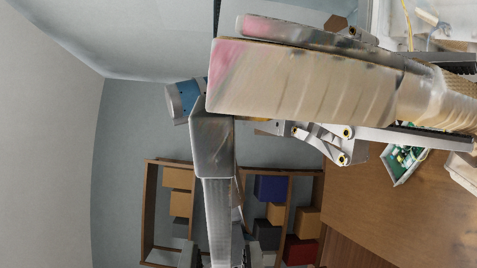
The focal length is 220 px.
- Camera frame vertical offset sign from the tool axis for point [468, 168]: up
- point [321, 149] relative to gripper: right: 73 mm, up: 19 mm, forward: 73 mm
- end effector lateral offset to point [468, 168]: right: 217 mm
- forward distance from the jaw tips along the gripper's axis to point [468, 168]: 21 mm
